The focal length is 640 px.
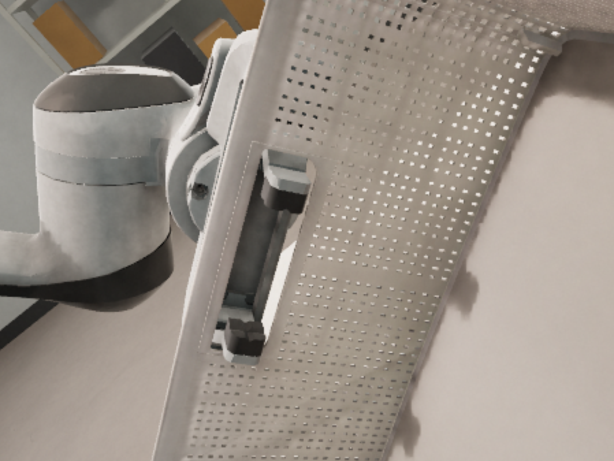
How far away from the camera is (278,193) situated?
0.910 feet

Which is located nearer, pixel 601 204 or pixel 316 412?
pixel 601 204

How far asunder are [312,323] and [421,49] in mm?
141

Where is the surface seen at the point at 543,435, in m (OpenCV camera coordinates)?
(0.089, 0.078, 0.244)

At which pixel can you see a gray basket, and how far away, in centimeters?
(536, 396), 25.2 centimeters

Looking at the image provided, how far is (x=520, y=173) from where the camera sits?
29.0 cm

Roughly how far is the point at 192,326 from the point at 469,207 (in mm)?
148

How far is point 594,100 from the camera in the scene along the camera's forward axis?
0.830 feet

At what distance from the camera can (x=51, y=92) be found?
0.43 metres

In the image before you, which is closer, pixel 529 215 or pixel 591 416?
pixel 591 416

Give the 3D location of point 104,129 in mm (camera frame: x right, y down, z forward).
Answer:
(-133, -66, 420)

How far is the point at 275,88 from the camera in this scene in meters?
0.28

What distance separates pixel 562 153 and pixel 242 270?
0.17 meters

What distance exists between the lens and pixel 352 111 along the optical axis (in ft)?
0.95

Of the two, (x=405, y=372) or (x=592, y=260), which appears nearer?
(x=592, y=260)

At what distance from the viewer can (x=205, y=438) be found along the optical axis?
34.1 centimetres

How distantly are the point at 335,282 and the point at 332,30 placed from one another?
12.0cm

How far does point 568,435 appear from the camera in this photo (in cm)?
23.2
